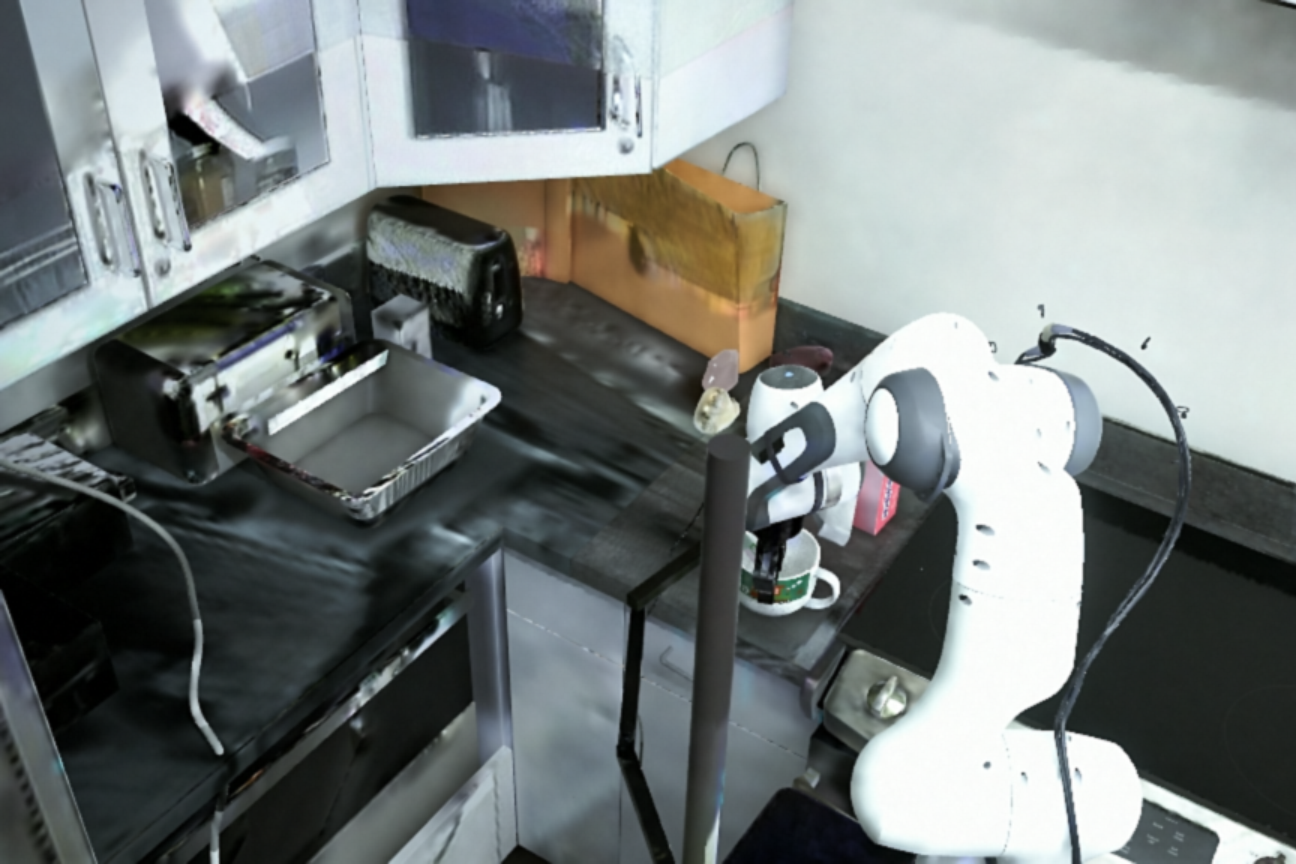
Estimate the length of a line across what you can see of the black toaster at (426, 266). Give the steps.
Physical span ≈ 28.1 cm
Opposite edges: (366, 244), (523, 303)
Span in pixels = √((523 - 366)² + (303 - 244)²) = 168 px
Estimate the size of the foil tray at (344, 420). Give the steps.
Physical span ≈ 30.6 cm
Opposite edges: (282, 490), (445, 365)
Span in pixels = √((445 - 282)² + (490 - 365)²) = 205 px
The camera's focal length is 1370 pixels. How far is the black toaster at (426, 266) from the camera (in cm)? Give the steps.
Distance from the camera = focal length · physical span / span in pixels = 1370 · 28.1 / 168 = 229.1 cm
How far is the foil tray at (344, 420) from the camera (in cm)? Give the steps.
Distance from the camera = focal length · physical span / span in pixels = 1370 · 30.6 / 205 = 204.5 cm
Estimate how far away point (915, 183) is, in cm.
212.5
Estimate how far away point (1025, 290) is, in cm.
212.2
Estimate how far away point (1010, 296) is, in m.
2.141
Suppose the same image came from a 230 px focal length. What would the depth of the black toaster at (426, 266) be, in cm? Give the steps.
Distance from the camera = focal length · physical span / span in pixels = 230 · 28.1 / 168 = 38.5 cm
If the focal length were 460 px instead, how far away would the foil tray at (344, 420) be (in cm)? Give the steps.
Distance from the camera = focal length · physical span / span in pixels = 460 · 30.6 / 205 = 68.7 cm
